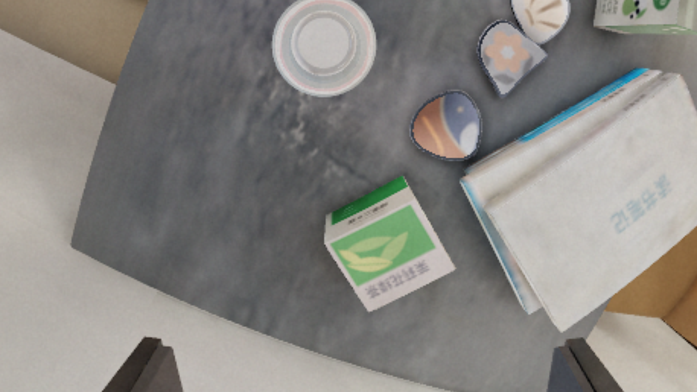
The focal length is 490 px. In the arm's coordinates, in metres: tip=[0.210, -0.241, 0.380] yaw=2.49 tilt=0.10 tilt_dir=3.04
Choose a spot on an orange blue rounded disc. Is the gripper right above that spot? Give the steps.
Orange blue rounded disc: pixel (460, 119)
Going straight down, the gripper lands at: (333, 124)
Gap right in the image ~ 0.118 m
Gap up in the image ~ 0.005 m
Image right, in the arm's axes = (cos(yaw), sin(yaw)) = (cos(2.49), sin(2.49)) = (-0.795, 0.606)
Image up, in the arm's axes = (-sin(yaw), cos(yaw)) = (-0.606, -0.795)
Move = gap right * image right + gap up * image up = 0.118 * (-0.795, 0.606) + 0.005 * (-0.606, -0.795) = (-0.097, 0.068) m
New position = tip + move = (0.210, -0.241) + (-0.097, 0.068) = (0.113, -0.173) m
Distance to move = sqrt((-0.097)**2 + 0.068**2) = 0.118 m
Lined up (within 0.02 m)? 0.118 >= 0.02, so no
